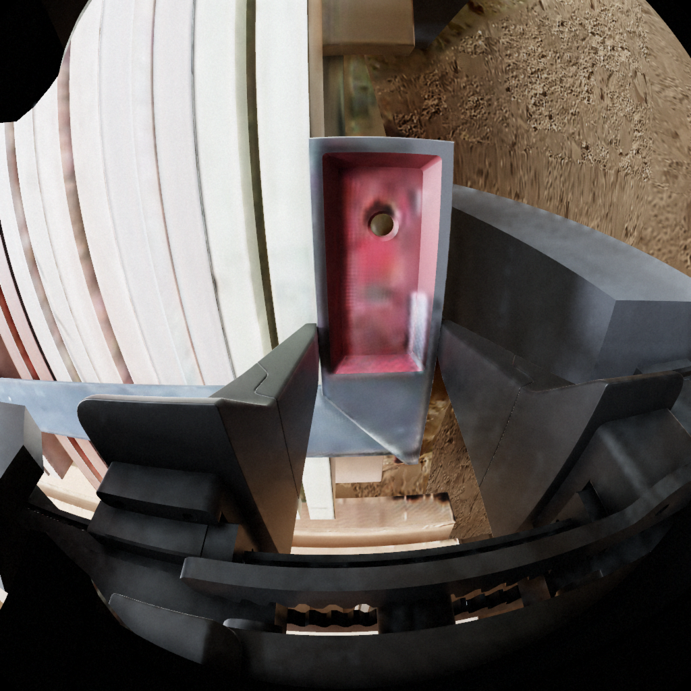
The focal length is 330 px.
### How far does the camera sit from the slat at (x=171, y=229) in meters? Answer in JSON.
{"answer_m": 0.093}

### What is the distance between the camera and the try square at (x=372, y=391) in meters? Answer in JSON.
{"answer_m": 0.119}

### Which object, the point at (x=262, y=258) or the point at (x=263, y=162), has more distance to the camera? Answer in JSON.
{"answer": "point at (x=262, y=258)"}

